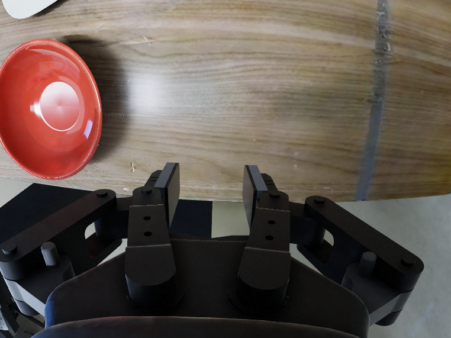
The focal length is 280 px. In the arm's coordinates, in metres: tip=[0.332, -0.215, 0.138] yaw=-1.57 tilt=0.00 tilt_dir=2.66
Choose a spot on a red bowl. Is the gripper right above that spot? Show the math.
Red bowl: pixel (40, 77)
Where the gripper would land: (214, 120)
Error right in the image ≈ -0.228 m
Error up in the image ≈ 0.053 m
Image right, in the arm's axes = (cos(yaw), sin(yaw)) = (cos(-1.57), sin(-1.57)) = (0.001, -1.000)
Image up, in the arm's axes = (-sin(yaw), cos(yaw)) = (1.000, 0.001)
Move = error right × image right + error up × image up = -0.228 × (0.001, -1.000) + 0.053 × (1.000, 0.001) = (0.053, 0.228) m
New position = tip + move = (0.332, -0.215) + (0.053, 0.228) = (0.385, 0.013) m
Length of the move = √(0.053² + 0.228²) = 0.234 m
Lined up (within 0.02 m)? 0.234 ≥ 0.02, so no
